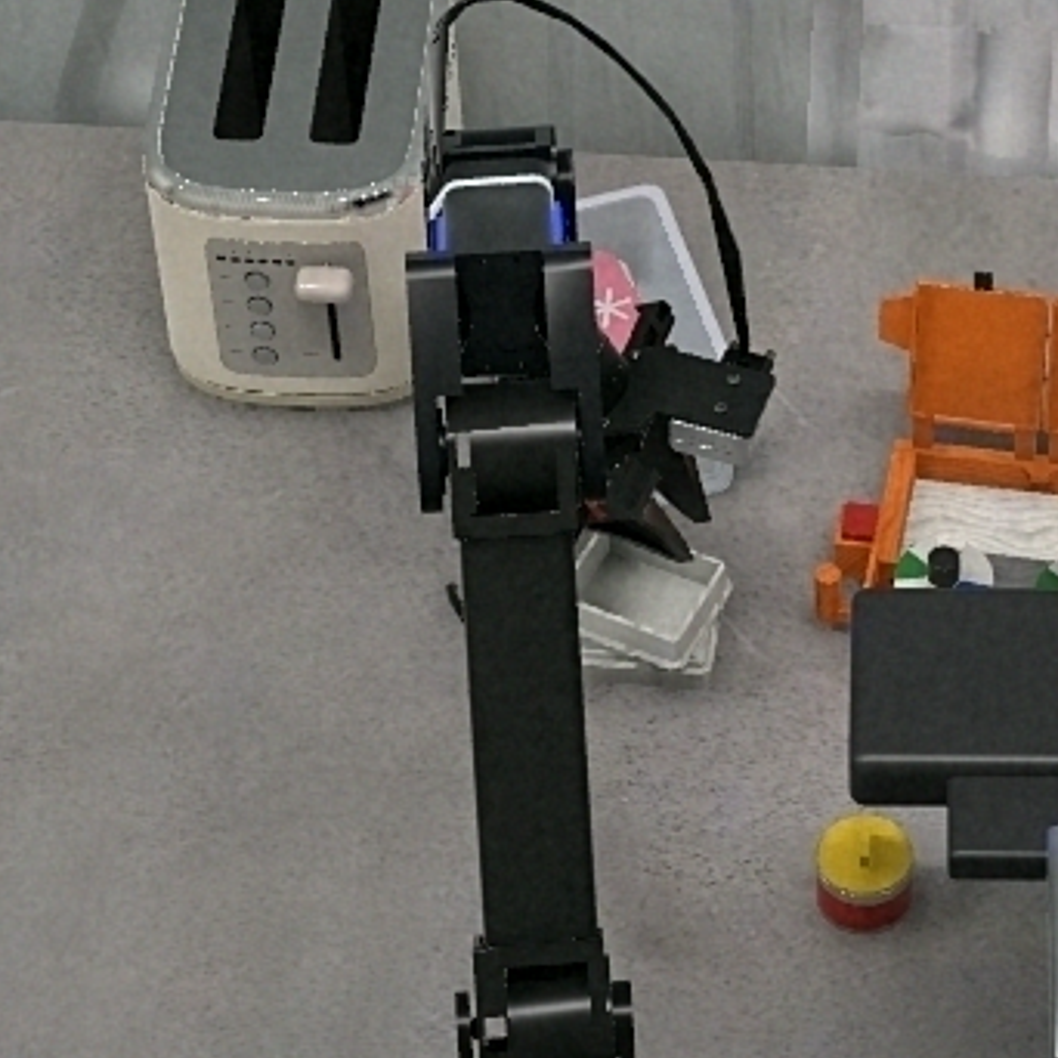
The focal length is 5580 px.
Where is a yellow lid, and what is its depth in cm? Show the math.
Location: (873, 846)
Edge pixels: (816, 855), (912, 855)
Size in the image = 912 − 816 = 96 px
True size ≈ 4.9 cm
Distance from the camera = focal length × true size ÷ size in the image = 5580 × 4.9 ÷ 96 = 284.8 cm
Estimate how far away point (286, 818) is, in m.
2.91
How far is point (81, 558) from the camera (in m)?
3.02
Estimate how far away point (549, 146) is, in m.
2.72
